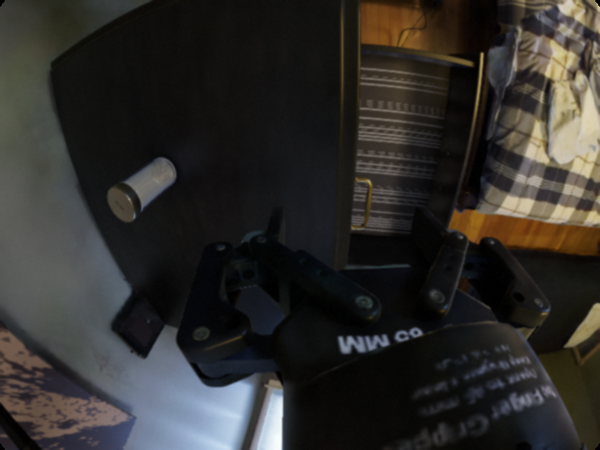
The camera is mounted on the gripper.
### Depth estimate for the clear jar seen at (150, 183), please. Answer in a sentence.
From the lens, the clear jar seen at (150, 183) is about 25.4 centimetres away.

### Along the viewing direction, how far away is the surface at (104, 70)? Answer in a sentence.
The z-distance from the camera to the surface at (104, 70) is 22.8 centimetres.

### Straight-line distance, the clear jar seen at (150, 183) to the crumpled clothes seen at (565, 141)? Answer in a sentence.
The estimated distance from the crumpled clothes seen at (565, 141) to the clear jar seen at (150, 183) is 117.2 centimetres.

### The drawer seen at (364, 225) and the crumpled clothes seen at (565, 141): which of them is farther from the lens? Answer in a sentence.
Of the drawer seen at (364, 225) and the crumpled clothes seen at (565, 141), the one with the larger depth is the crumpled clothes.

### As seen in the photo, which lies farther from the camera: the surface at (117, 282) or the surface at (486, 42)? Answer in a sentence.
Between the surface at (117, 282) and the surface at (486, 42), the object deeper in the scene is the surface at (486, 42).

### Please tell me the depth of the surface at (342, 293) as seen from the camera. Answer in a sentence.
The surface at (342, 293) lies at roughly 7.9 centimetres from the camera.

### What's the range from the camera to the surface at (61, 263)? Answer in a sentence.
Measured from the camera, the surface at (61, 263) is 32.6 centimetres away.

